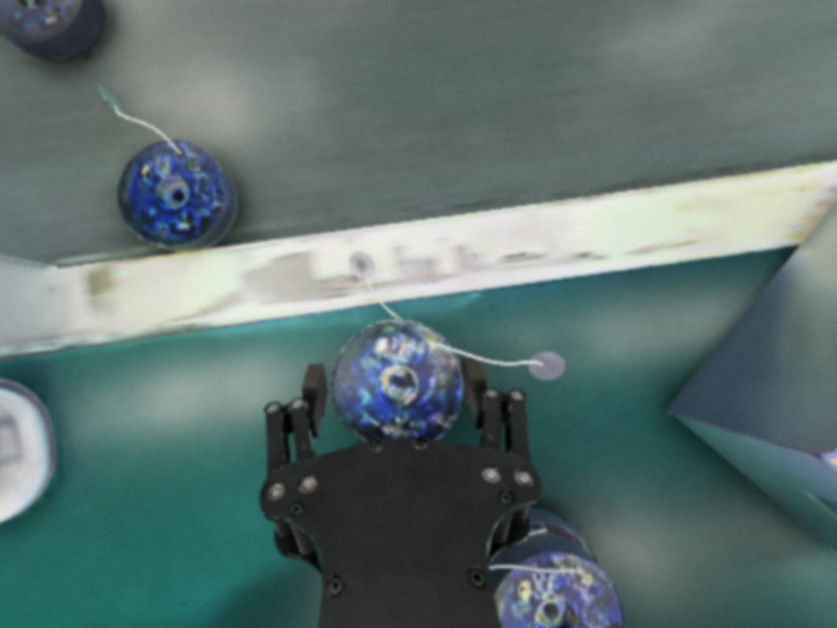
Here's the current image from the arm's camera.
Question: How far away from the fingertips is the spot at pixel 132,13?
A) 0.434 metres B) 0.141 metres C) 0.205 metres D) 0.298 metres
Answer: D

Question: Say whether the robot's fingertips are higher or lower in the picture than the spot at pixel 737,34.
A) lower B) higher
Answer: A

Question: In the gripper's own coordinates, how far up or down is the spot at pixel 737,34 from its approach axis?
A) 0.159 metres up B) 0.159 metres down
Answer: A

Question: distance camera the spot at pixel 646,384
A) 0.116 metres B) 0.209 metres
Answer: B

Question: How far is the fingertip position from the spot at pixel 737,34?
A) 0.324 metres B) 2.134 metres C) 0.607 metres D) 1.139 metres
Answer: A

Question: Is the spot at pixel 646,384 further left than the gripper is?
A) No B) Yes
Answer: A

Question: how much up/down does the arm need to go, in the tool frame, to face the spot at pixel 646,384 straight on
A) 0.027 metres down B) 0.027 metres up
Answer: A

